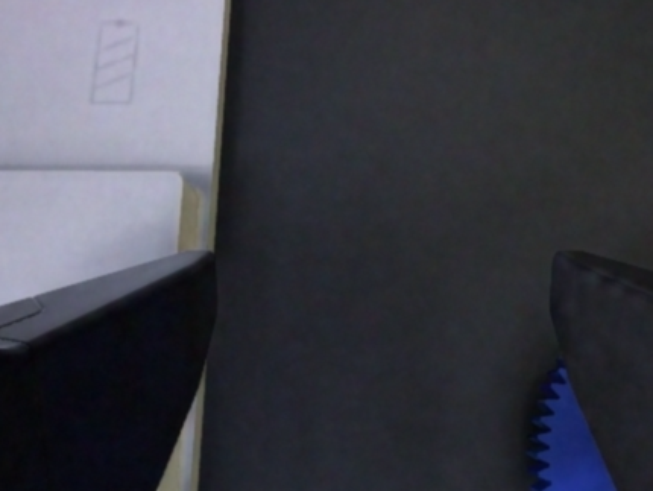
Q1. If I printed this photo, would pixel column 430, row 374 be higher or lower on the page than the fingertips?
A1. Lower.

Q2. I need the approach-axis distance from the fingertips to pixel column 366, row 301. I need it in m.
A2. Approximately 0.03 meters.

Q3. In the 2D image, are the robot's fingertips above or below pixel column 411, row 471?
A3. Above.

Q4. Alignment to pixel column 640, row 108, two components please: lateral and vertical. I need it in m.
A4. Right: 0.06 meters; up: 0.02 meters.

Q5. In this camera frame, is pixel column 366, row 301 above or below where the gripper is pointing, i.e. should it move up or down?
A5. Down.

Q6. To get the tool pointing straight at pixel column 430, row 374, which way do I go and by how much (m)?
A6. Right: 0.01 meters; down: 0.03 meters.

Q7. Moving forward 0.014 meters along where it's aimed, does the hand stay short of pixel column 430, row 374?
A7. Yes.

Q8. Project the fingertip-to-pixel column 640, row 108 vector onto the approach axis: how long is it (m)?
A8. Approximately 0.06 meters.

